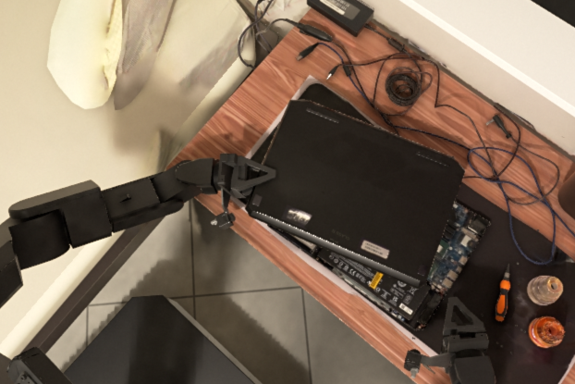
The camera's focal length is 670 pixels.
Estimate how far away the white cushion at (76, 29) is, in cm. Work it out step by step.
Real size ≈ 20.6 cm
Opposite edges: (51, 26), (121, 35)
Size in pixels = sqrt((121 - 51)^2 + (35 - 26)^2) = 71 px
Depth = focal length * real size / size in pixels = 670 * 20.6 / 71 = 194.4 cm
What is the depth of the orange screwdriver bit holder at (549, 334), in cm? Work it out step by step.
Real size ≈ 5.5 cm
Opposite edges: (546, 316), (546, 347)
Size in pixels = 347 - 316 = 31 px
Depth = focal length * real size / size in pixels = 670 * 5.5 / 31 = 118.9 cm
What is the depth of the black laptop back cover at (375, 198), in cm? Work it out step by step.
Real size ≈ 36.9 cm
Opposite edges: (265, 155), (445, 226)
Size in pixels = sqrt((445 - 265)^2 + (226 - 155)^2) = 193 px
Depth = focal length * real size / size in pixels = 670 * 36.9 / 193 = 128.1 cm
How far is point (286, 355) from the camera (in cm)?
205.1
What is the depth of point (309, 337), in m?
2.065
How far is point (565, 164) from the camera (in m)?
1.365
